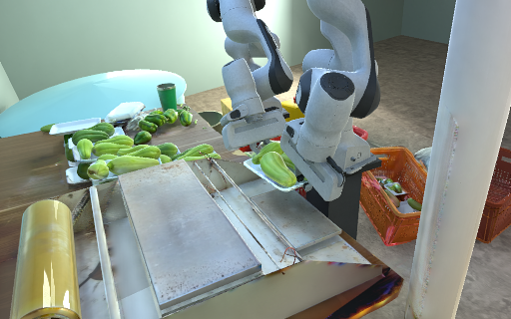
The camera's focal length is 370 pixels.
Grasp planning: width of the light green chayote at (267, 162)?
Approximately 2.0 in
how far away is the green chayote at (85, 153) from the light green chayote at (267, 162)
Approximately 27.2 in
